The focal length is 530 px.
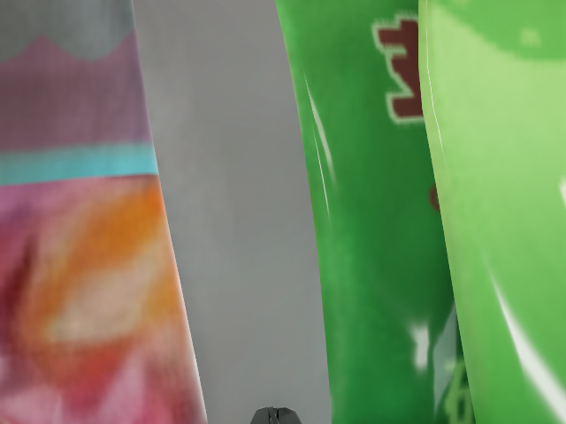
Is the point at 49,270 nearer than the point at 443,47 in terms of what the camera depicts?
No

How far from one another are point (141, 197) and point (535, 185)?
0.06 meters

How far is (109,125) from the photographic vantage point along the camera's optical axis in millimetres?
89

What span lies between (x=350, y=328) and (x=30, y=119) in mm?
61

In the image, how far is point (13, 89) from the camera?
0.281 feet

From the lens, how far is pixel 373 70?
75 millimetres

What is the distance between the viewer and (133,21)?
0.09 meters

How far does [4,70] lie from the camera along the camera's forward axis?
0.09 m

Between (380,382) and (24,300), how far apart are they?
0.05m

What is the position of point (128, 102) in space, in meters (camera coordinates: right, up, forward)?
(-0.027, 0.019, 0.092)

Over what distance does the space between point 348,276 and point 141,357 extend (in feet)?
0.12

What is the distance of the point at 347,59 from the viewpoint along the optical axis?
0.246ft

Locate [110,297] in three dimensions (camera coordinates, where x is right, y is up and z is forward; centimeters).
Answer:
(-2.8, -1.4, 8.4)

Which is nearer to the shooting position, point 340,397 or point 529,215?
point 529,215

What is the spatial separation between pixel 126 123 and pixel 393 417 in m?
0.06

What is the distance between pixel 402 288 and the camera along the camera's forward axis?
7.1 centimetres

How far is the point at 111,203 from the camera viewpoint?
0.286 feet

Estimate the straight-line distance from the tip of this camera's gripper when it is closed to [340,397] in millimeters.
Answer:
30

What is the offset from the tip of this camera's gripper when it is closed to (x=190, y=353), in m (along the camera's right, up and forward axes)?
(-0.014, 0.017, -0.006)

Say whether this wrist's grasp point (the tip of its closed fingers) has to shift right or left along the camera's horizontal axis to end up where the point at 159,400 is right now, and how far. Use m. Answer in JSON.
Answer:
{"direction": "left", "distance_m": 0.018}

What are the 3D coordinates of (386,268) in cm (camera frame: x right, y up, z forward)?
(1.4, -0.8, 7.1)

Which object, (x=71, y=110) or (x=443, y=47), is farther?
(x=71, y=110)

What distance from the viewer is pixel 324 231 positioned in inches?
2.89
